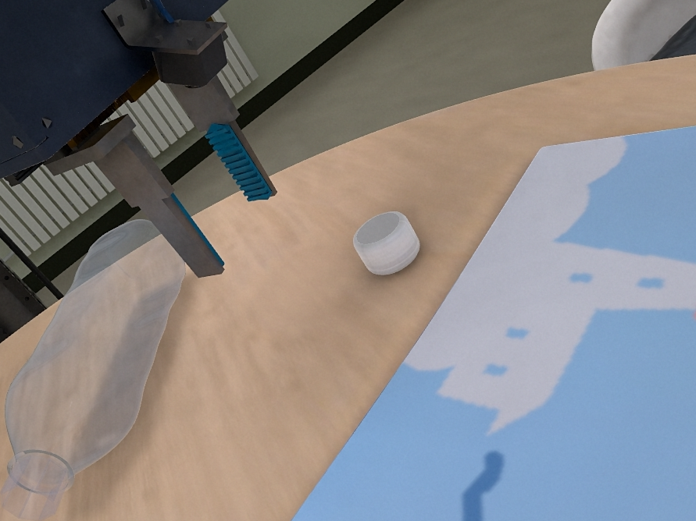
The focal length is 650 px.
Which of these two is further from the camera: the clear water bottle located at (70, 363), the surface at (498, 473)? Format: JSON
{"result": "clear water bottle located at (70, 363)"}
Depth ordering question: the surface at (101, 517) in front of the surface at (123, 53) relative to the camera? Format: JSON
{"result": false}
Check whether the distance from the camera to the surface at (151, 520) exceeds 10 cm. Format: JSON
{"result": true}
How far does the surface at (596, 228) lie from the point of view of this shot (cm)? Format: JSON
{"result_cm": 29.8}
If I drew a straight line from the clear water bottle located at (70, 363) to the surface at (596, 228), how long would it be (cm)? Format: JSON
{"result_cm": 26.6}
